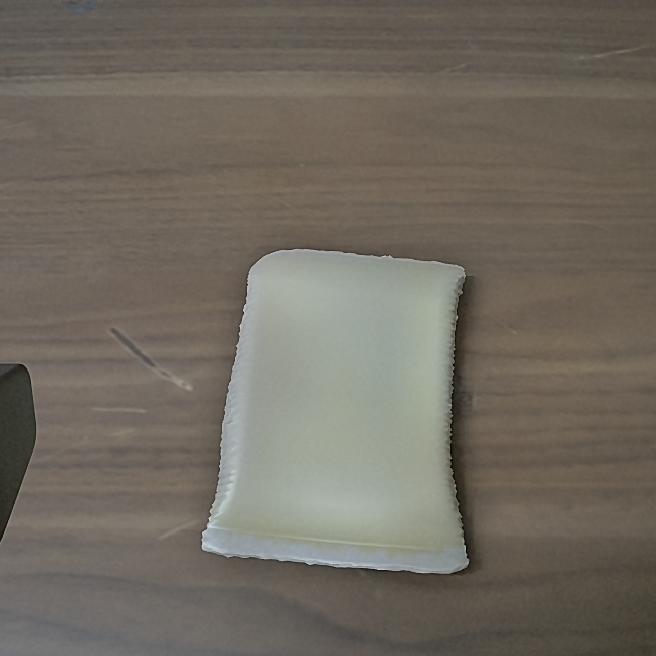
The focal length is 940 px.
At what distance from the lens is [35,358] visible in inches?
13.04

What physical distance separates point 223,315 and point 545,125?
0.148 meters

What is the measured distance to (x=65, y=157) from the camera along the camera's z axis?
36.6 centimetres

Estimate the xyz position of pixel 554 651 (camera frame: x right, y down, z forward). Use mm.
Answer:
(69, 99, 286)

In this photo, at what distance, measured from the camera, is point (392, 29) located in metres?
0.388

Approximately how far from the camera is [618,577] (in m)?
0.294

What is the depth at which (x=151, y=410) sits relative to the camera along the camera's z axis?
322 millimetres

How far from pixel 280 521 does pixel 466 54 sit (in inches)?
8.19

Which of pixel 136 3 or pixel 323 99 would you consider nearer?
pixel 323 99

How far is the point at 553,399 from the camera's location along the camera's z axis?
319 millimetres

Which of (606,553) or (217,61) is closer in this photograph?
(606,553)

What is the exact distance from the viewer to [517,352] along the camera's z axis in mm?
326

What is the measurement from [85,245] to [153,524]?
11.0cm

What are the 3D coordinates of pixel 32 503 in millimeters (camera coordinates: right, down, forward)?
(-97, 58, 310)

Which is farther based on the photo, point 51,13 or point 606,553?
point 51,13

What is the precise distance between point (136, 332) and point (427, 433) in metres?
0.111

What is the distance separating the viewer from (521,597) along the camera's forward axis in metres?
0.292

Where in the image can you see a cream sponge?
[308,397]
